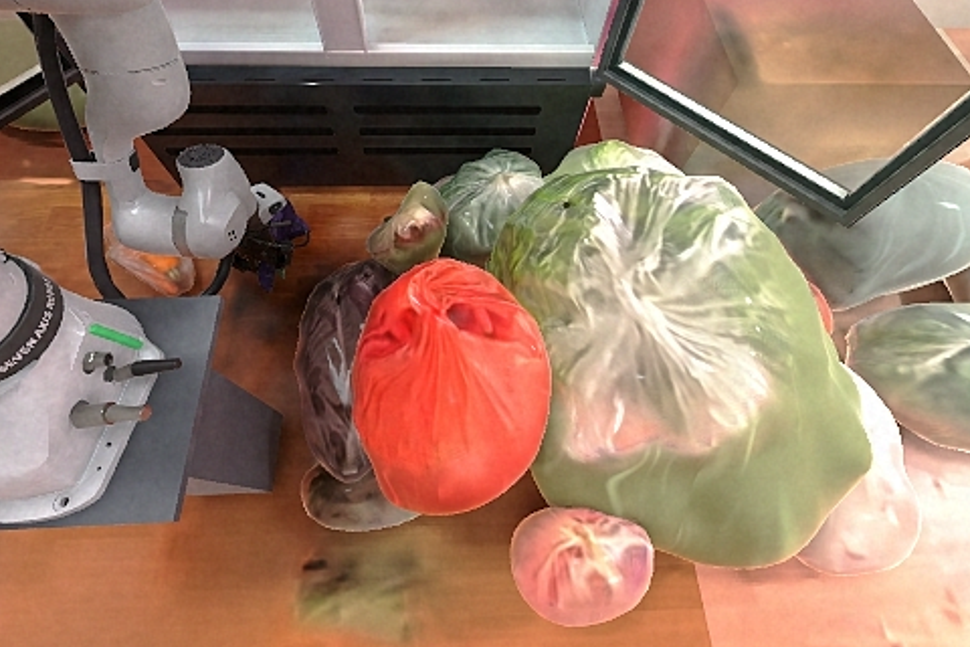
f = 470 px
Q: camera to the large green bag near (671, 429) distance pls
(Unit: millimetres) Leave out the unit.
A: 573
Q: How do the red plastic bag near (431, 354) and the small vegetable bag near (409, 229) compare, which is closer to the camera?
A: red plastic bag
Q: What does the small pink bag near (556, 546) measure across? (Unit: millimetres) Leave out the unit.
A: 188
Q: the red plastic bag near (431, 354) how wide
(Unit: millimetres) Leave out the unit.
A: 275
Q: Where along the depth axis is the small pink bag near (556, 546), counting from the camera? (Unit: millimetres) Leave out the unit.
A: 610
